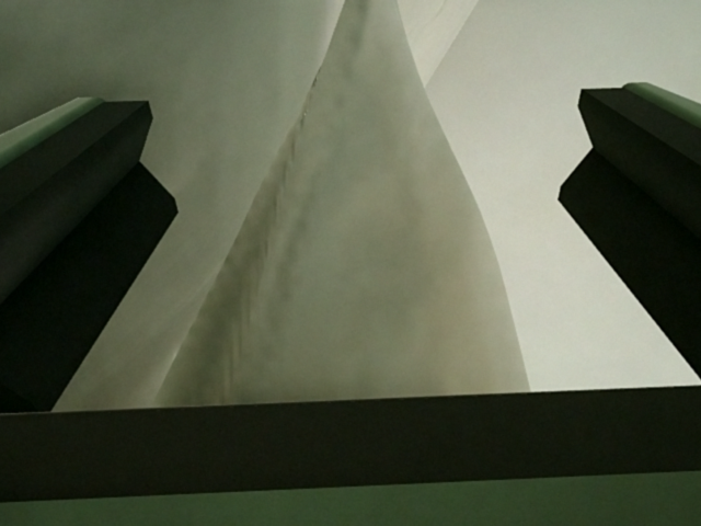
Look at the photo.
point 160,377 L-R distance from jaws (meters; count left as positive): 0.177
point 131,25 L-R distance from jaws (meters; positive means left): 0.045
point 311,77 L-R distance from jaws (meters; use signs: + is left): 0.020
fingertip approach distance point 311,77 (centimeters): 11.6
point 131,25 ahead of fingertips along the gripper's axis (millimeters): 6
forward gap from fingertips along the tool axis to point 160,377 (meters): 0.206
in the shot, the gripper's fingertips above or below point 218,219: above
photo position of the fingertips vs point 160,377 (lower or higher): higher
